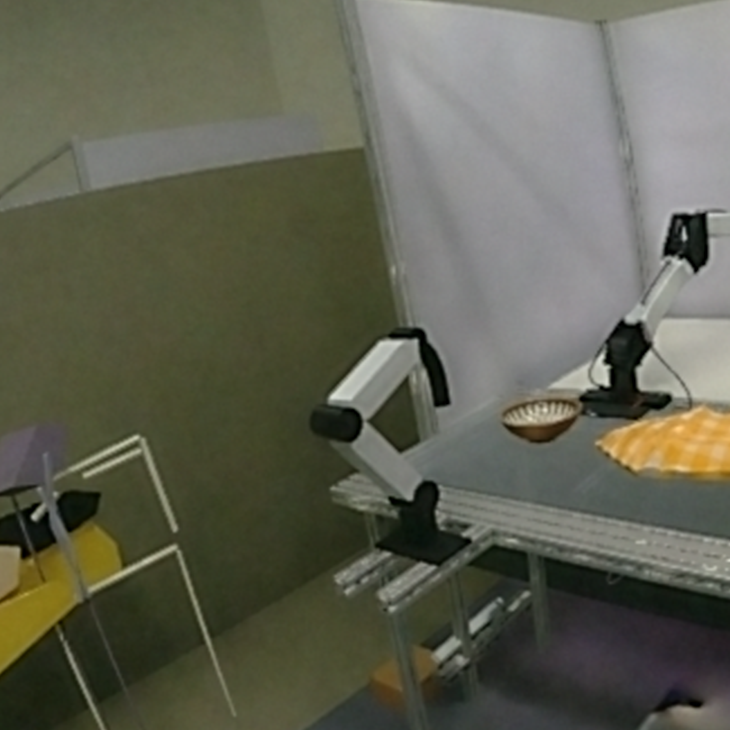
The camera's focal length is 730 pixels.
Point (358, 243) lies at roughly 2.62 m from the camera.
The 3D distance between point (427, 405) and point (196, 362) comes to 0.92 m.
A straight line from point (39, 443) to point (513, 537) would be 0.98 m long.
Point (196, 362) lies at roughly 2.18 m from the camera.
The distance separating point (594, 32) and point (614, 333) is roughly 1.09 m.
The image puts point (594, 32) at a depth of 1.98 m.
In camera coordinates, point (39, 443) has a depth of 1.41 m.
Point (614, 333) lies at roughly 1.46 m from the camera.
